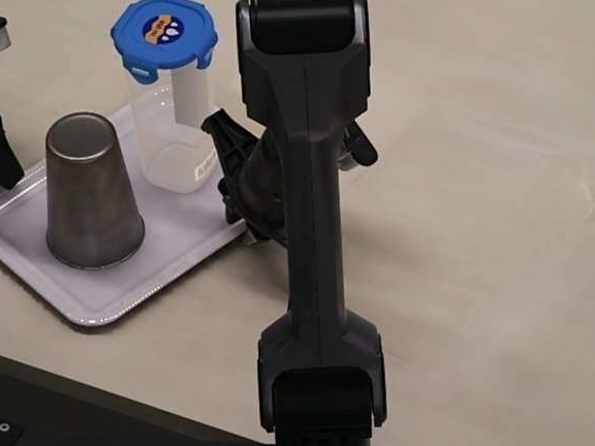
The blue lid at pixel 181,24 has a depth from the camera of 272 centimetres.
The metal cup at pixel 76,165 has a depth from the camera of 269 centimetres.
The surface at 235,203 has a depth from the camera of 270 centimetres.
